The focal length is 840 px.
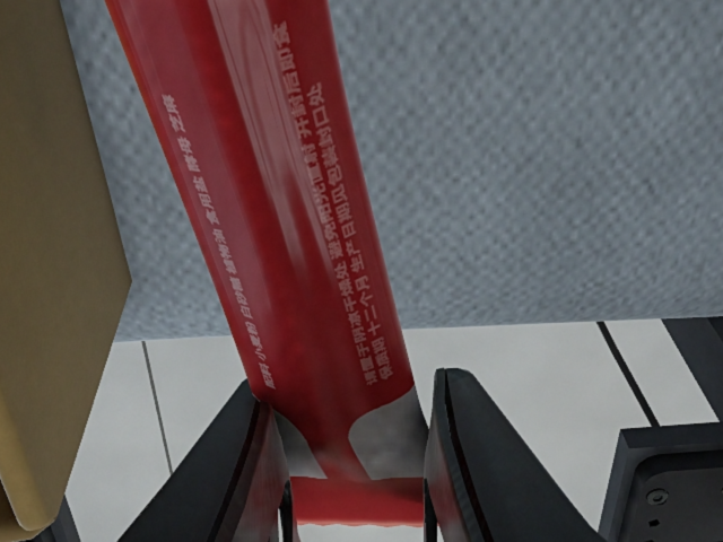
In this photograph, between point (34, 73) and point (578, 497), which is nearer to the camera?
point (34, 73)

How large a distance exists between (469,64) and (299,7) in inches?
8.11

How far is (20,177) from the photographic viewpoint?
0.19 metres

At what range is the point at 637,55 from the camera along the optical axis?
26.3 cm

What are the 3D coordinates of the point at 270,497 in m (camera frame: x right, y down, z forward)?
(-0.009, 0.022, 0.082)

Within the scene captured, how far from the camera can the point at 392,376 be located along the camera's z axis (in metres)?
0.09

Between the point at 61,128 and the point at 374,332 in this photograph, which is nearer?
the point at 374,332

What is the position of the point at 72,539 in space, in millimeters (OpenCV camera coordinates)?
(-131, 121, 384)

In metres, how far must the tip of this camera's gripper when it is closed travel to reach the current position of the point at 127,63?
0.18

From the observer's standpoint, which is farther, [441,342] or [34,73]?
[441,342]

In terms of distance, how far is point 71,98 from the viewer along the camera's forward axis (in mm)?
240

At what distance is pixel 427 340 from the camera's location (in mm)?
754

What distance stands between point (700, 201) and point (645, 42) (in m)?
0.07

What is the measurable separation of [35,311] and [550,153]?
0.558ft

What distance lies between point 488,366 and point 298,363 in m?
0.71

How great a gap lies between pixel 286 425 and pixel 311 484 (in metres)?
0.01

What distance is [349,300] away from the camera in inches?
3.08

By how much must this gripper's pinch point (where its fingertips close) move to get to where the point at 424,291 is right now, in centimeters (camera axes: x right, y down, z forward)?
(2.4, -1.0, 21.1)

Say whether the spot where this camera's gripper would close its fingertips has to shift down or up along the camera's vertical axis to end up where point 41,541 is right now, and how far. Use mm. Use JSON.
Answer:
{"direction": "down", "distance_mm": 97}

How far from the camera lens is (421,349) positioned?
2.492ft

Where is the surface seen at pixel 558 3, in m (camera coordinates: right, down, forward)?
(0.059, -0.080, 0.251)

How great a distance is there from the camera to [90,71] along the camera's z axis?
0.826ft

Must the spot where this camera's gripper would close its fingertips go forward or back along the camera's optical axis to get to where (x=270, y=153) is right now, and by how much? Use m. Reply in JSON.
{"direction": "back", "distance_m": 0.031}

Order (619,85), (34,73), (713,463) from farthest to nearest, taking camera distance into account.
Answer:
1. (713,463)
2. (619,85)
3. (34,73)

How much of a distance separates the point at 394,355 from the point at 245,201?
24 millimetres

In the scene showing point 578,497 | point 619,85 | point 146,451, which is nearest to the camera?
point 619,85

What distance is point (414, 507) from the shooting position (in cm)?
10.2
